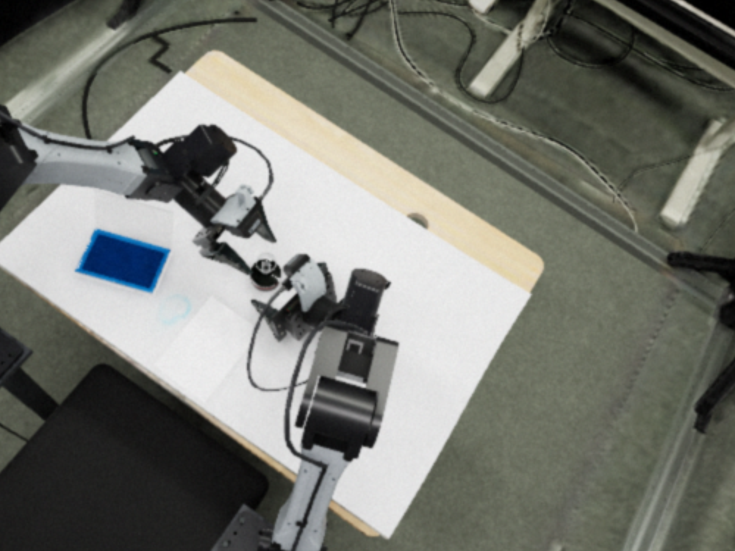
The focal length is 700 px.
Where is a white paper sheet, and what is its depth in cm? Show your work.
Location: (218, 353)
Edges: (179, 383), (234, 313)
Apparent span = √((234 - 179)² + (383 - 313)²) = 89 px
Physical span ≈ 14.5 cm
Distance from the camera = focal length · physical span / apparent span = 700 · 14.5 / 89 = 114.0 cm
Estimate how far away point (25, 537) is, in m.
1.15
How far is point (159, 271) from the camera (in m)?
1.17
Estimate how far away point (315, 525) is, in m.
0.85
